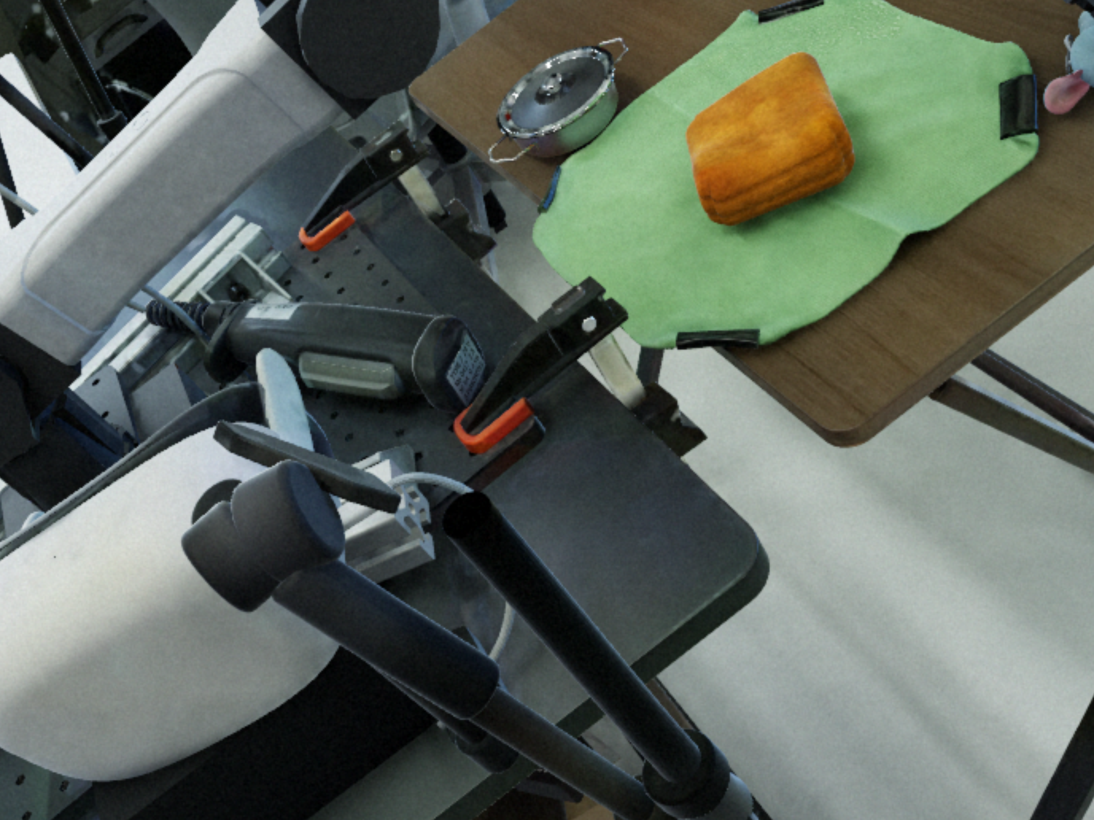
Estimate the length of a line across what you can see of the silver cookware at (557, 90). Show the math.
Physical size ≈ 9.9 cm
Opposite edges: (502, 127), (612, 54)
Size in the image = √((612 - 502)² + (127 - 54)²) = 132 px
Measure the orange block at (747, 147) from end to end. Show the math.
Physical size ≈ 9.2 cm
Opposite edges: (692, 171), (837, 109)
Size in the image = √((837 - 692)² + (171 - 109)²) = 158 px
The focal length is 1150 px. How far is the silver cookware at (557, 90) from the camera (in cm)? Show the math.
Depth = focal length · physical size / size in the image = 1150 · 9.9 / 132 = 86.2 cm
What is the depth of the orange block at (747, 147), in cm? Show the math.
Depth = focal length · physical size / size in the image = 1150 · 9.2 / 158 = 67.0 cm
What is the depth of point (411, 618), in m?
0.331
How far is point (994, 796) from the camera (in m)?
1.121
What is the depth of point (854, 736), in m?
1.221
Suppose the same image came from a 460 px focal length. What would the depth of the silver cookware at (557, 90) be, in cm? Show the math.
Depth = focal length · physical size / size in the image = 460 · 9.9 / 132 = 34.5 cm
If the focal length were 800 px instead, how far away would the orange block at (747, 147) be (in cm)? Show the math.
Depth = focal length · physical size / size in the image = 800 · 9.2 / 158 = 46.6 cm
